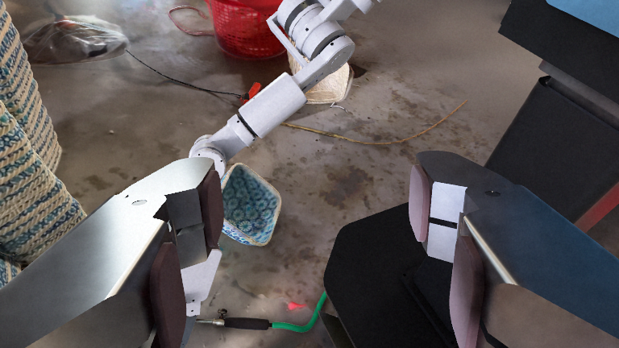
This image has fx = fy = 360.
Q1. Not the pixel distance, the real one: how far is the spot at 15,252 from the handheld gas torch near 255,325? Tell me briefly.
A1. It comes to 25.8 inches.

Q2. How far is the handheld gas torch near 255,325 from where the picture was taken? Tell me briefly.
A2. 37.0 inches or so.

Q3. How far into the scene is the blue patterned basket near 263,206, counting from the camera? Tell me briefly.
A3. The depth is 48.0 inches.

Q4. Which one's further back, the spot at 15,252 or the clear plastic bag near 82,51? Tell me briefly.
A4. My answer is the clear plastic bag near 82,51.

